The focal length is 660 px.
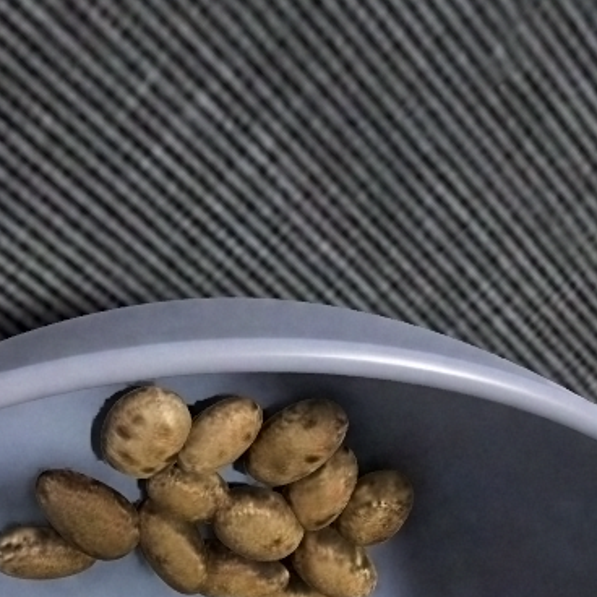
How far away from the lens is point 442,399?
0.111 meters

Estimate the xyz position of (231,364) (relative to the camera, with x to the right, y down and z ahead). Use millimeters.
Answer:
(-5, 5, 52)

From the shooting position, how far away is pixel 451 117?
0.411ft

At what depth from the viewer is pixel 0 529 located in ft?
0.404

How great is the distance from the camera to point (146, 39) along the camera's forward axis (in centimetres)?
11.3

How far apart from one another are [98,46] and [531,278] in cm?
9.3

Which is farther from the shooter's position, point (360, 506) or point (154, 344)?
point (360, 506)

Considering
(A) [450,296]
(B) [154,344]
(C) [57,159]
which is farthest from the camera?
(A) [450,296]

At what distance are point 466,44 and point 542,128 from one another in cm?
2.2

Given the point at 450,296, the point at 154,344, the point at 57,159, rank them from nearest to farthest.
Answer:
the point at 154,344 < the point at 57,159 < the point at 450,296

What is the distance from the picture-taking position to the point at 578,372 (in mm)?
147

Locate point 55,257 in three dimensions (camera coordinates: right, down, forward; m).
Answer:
(-0.045, -0.008, 0.121)

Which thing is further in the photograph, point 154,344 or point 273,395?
point 273,395

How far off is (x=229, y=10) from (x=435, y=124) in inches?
1.65

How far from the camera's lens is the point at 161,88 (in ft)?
0.378

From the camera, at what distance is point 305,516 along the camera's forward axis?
0.420 feet

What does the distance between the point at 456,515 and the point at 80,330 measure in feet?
0.321

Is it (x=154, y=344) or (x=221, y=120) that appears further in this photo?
(x=221, y=120)

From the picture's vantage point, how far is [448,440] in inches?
4.79

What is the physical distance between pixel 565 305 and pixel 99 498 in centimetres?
10.2

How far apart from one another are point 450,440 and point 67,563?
0.251ft

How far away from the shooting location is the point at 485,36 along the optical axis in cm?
12.2

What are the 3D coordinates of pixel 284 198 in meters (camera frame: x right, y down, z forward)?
(-0.003, -0.019, 0.125)
